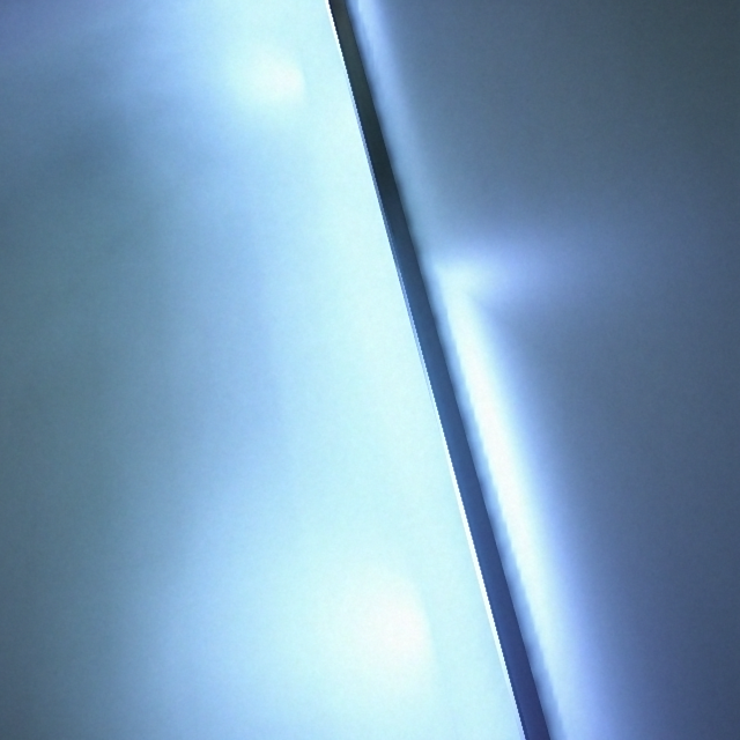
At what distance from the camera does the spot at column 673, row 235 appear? Roughly 162 millimetres.
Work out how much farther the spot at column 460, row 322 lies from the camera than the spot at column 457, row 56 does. Depth difference is 72 millimetres.
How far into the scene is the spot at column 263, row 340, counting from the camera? It's roughly 504 millimetres from the lens.
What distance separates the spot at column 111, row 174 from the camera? Estimated at 576 millimetres.
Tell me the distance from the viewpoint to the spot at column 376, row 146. 495 millimetres or so.
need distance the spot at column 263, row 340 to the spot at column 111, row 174 I'd say 137 millimetres.
